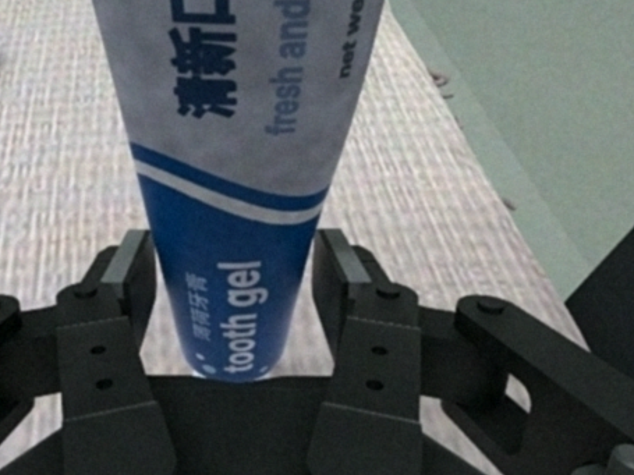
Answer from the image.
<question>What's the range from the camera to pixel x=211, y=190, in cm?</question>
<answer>11.6 cm</answer>
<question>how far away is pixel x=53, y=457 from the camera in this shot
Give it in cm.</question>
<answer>6.7 cm</answer>
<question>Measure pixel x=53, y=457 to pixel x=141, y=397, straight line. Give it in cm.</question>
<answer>1.4 cm</answer>
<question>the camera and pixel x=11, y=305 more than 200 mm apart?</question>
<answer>No</answer>
